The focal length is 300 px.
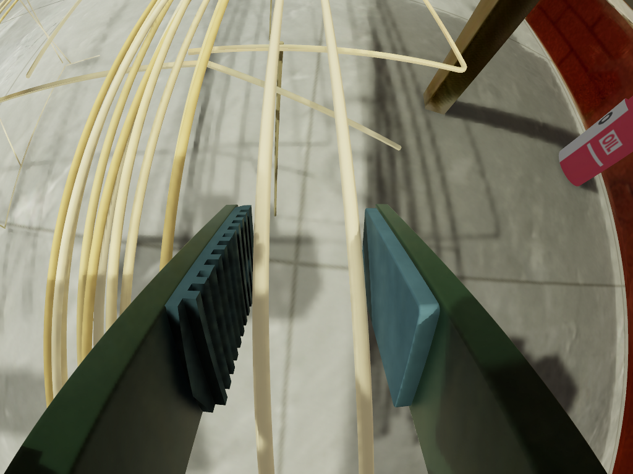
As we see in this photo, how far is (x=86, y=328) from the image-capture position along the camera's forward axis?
0.204ft

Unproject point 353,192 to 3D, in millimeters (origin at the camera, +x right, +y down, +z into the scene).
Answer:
(9, -11, 77)

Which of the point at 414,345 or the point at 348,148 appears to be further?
the point at 348,148

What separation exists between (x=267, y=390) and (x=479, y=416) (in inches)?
1.87

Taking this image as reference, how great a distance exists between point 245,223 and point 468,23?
321mm

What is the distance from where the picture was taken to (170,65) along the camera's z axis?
0.092 m

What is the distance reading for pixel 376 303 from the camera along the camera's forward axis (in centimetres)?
6.5

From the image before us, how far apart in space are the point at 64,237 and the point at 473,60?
352mm

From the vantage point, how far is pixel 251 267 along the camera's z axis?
8.2 centimetres

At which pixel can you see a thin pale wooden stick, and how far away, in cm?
(358,321), 6.7 cm

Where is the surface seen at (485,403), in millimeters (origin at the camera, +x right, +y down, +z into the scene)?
(17, 17, 24)

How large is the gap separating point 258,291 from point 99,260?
0.048 meters

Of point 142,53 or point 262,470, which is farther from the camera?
point 142,53

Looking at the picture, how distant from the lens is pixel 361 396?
0.062m

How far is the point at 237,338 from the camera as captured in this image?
0.061m

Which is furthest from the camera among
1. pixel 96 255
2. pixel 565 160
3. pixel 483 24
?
pixel 565 160

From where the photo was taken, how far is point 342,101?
0.086 m

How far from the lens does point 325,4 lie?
104 mm
